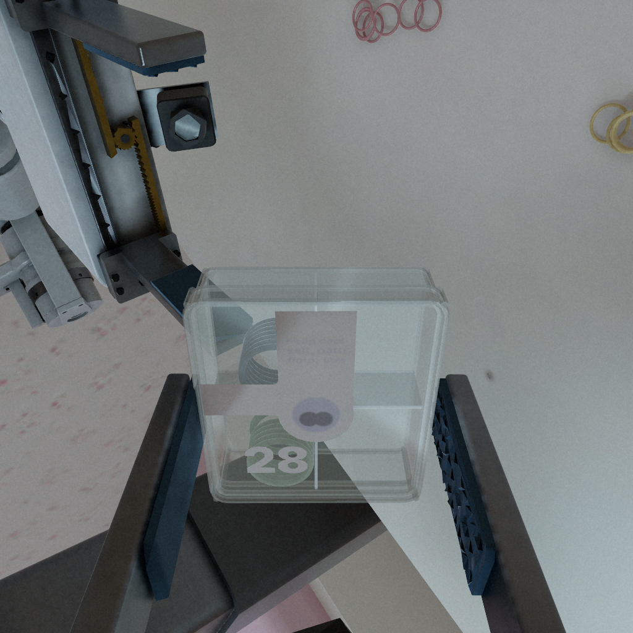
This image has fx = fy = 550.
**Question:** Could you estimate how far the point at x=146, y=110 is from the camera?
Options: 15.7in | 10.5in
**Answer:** 10.5in

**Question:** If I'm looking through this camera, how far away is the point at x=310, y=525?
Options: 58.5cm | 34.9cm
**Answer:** 58.5cm

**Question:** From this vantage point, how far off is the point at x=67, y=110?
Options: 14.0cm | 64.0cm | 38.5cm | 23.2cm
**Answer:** 23.2cm

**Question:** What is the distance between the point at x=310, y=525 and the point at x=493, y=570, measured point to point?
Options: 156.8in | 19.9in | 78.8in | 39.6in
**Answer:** 19.9in

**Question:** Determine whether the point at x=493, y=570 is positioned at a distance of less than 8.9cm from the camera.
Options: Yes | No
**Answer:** No

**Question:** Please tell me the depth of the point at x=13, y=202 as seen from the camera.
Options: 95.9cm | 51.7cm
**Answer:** 51.7cm

